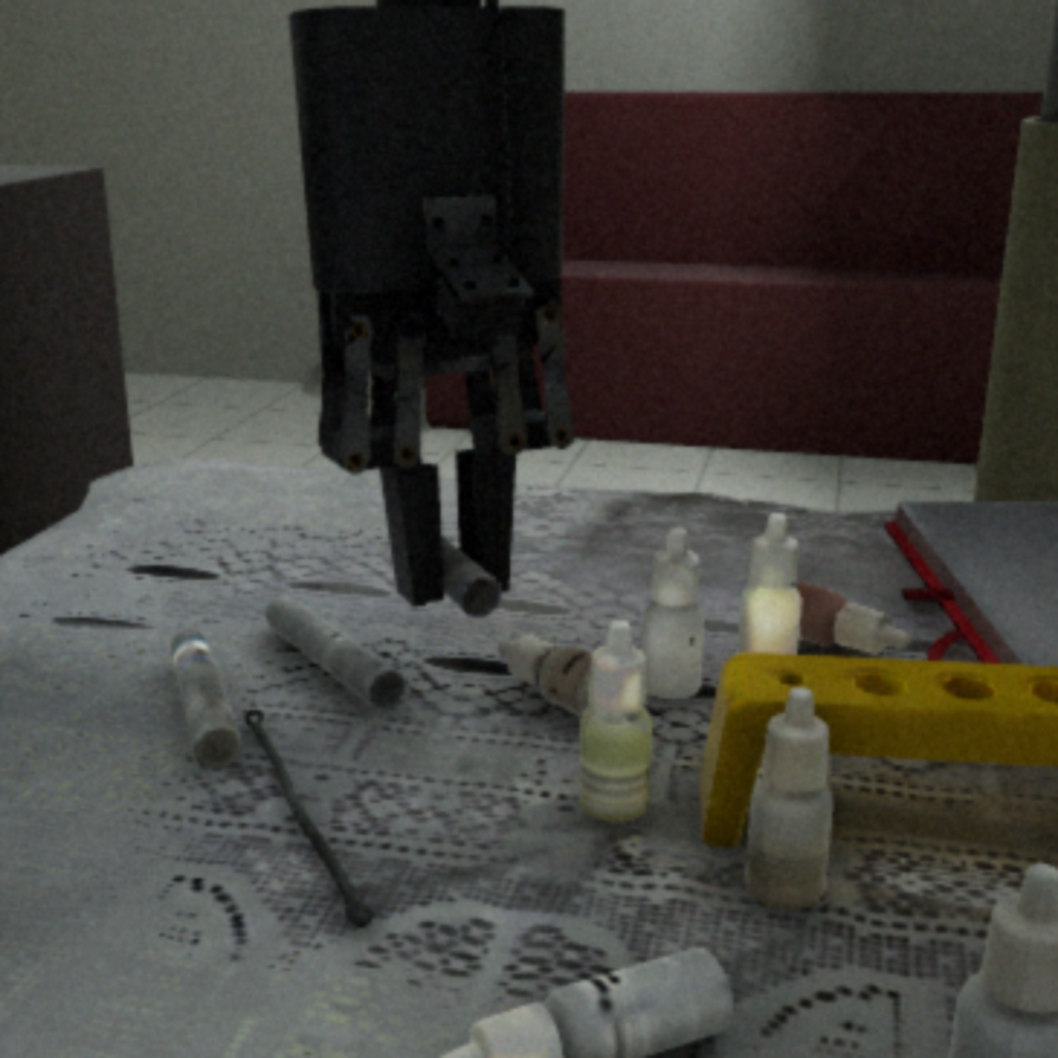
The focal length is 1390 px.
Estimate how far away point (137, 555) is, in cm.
69.9
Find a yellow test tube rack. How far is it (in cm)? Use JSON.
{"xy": [1042, 726], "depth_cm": 42.0}
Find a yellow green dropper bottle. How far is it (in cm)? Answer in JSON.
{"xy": [621, 763], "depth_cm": 45.0}
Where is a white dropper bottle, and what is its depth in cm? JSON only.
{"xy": [595, 1044], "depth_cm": 33.7}
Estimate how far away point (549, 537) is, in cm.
72.0
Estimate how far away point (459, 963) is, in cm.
39.1
